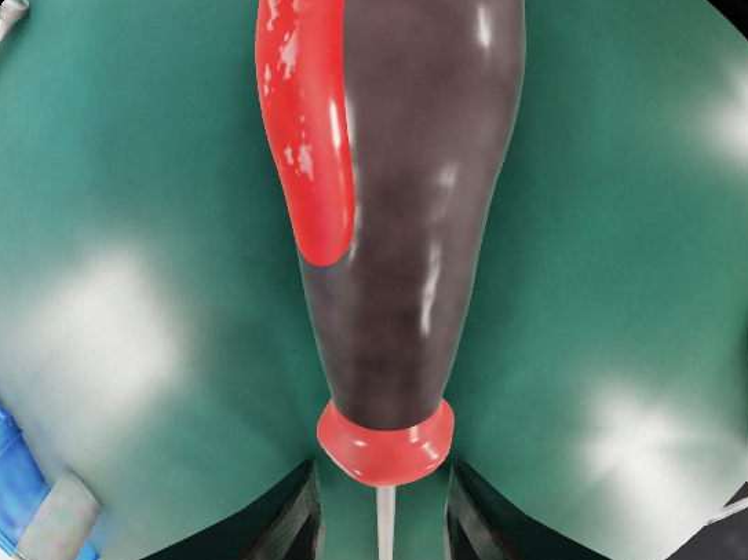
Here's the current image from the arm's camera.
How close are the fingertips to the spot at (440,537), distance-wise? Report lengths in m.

0.047

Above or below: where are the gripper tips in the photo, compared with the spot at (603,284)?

below

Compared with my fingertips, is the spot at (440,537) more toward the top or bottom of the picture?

bottom

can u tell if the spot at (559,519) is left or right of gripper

right

